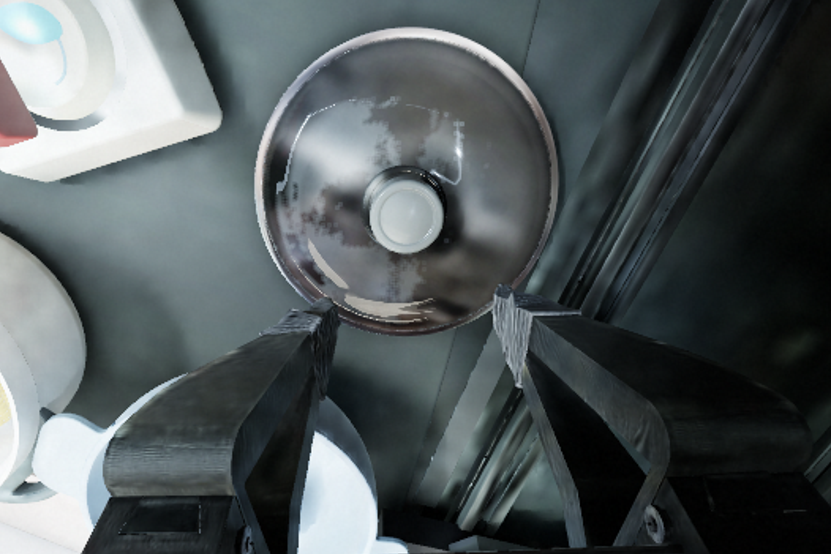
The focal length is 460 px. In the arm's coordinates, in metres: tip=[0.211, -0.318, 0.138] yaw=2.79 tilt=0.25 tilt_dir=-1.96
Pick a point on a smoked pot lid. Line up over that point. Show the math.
Smoked pot lid: at (413, 190)
Where the gripper would land: (405, 251)
Error right in the picture: about 0.003 m
Error up in the picture: about 0.027 m
Picture right, in the arm's axes = (cos(yaw), sin(yaw)) = (cos(2.79), sin(2.79)) = (-0.939, 0.344)
Picture up, in the arm's axes = (-sin(yaw), cos(yaw)) = (-0.344, -0.939)
Move = error right * picture right + error up * picture up = 0.003 * (-0.939, 0.344) + 0.027 * (-0.344, -0.939) = (-0.012, -0.024) m
New position = tip + move = (0.211, -0.318) + (-0.012, -0.024) = (0.199, -0.342) m
Length of the move = sqrt((-0.012)^2 + (-0.024)^2) = 0.027 m
Lined up already (within 0.02 m)? 0.027 >= 0.02, so no
